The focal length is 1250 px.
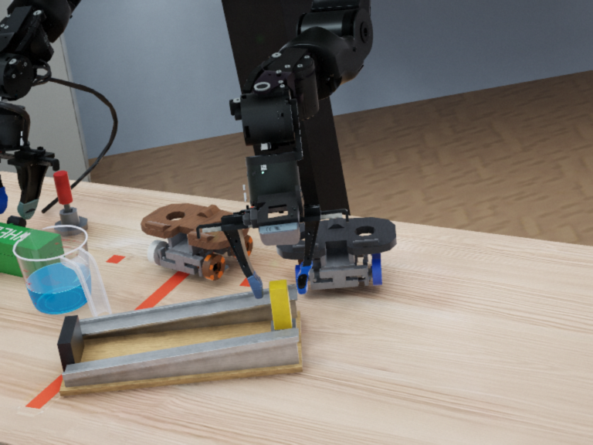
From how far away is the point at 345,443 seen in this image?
1.242 m

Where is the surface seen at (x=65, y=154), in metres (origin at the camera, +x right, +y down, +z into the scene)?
(-0.637, -0.188, 3.435)

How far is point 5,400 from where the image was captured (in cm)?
137.9

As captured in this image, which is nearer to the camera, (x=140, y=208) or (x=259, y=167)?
(x=259, y=167)

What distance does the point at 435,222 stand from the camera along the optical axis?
3296 mm

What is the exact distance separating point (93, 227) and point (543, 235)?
1685 millimetres

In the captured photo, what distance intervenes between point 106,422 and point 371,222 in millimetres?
415

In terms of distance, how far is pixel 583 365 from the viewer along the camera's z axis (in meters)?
1.320

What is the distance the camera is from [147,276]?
1.601 meters

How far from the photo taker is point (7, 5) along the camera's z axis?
3233mm

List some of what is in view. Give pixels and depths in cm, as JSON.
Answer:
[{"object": "clear beaker", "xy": [52, 259], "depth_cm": 148.9}, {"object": "yellow block", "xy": [282, 287], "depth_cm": 137.4}, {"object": "blue wheel", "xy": [374, 273], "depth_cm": 148.2}, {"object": "brown wheel", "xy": [214, 264], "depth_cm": 154.5}, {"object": "test rail", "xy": [137, 357], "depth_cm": 137.5}]

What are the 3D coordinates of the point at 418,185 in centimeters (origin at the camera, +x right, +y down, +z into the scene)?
(34.2, -10.5, 351.1)

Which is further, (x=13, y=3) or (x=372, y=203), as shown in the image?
(x=372, y=203)

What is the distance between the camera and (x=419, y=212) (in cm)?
335.5

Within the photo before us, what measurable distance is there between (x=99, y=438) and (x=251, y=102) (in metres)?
0.389

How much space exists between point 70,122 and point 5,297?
1.860m

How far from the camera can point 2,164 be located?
3412 mm

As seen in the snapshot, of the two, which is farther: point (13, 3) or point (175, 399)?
point (13, 3)
